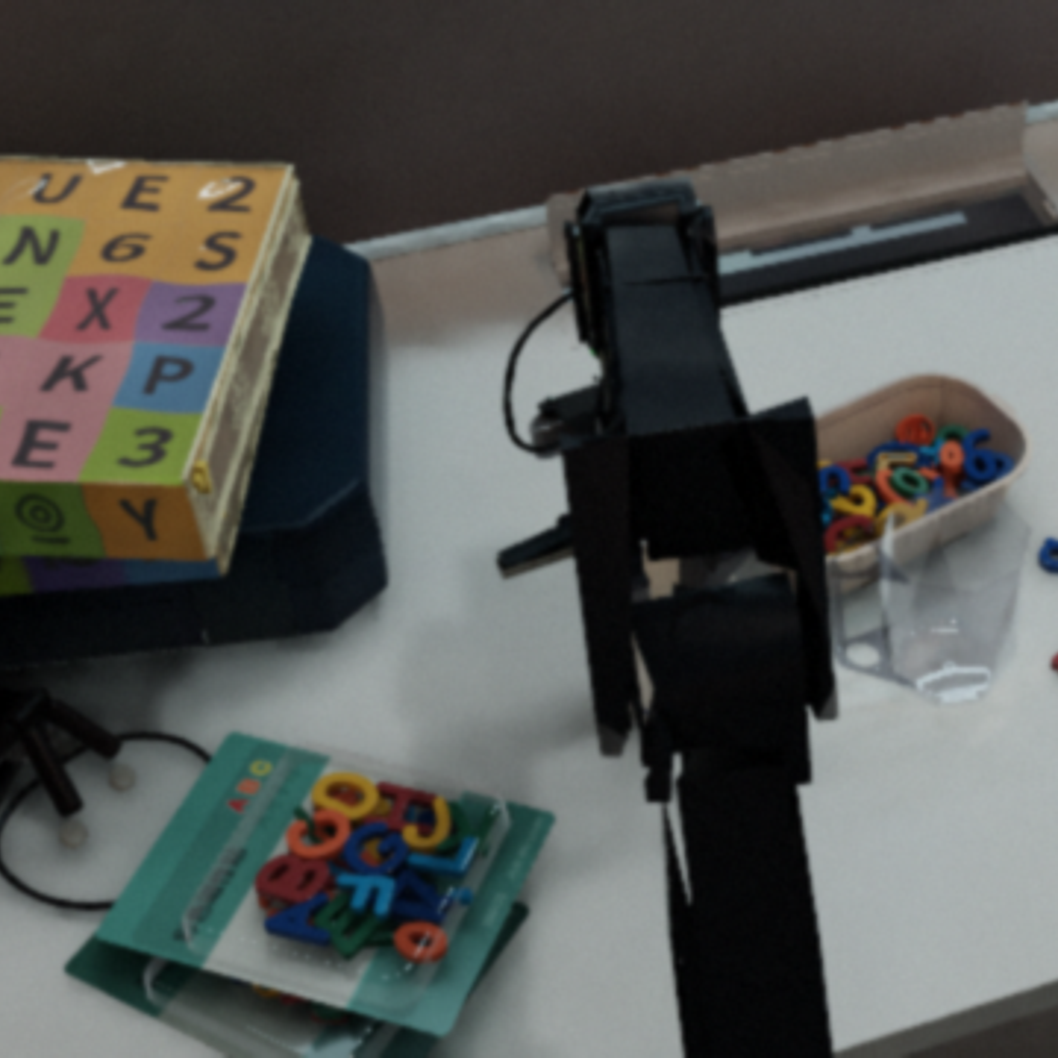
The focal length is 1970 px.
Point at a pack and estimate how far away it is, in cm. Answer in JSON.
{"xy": [312, 862], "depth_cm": 96.6}
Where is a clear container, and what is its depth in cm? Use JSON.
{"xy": [938, 580], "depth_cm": 111.7}
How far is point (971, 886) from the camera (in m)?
1.008
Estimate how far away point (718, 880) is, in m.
0.676
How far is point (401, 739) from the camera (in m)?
1.077
